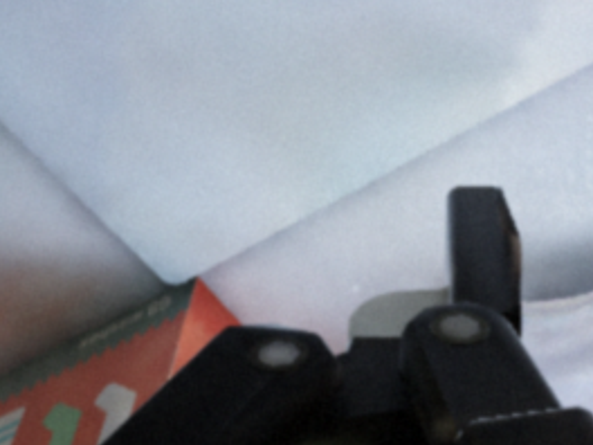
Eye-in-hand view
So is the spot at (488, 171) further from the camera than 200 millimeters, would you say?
Yep.
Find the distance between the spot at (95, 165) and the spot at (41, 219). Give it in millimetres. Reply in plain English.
The estimated distance from the spot at (41, 219) to the spot at (95, 165) is 45 millimeters.
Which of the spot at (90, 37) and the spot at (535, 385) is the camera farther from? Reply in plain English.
For the spot at (90, 37) versus the spot at (535, 385), the deeper object is the spot at (90, 37).
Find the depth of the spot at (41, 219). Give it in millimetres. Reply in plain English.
The camera sees the spot at (41, 219) at a depth of 522 millimeters.
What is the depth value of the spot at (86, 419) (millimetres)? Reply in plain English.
The z-distance from the camera to the spot at (86, 419) is 498 millimeters.
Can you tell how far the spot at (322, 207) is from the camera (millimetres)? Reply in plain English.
From where the picture was taken, the spot at (322, 207) is about 504 millimeters away.
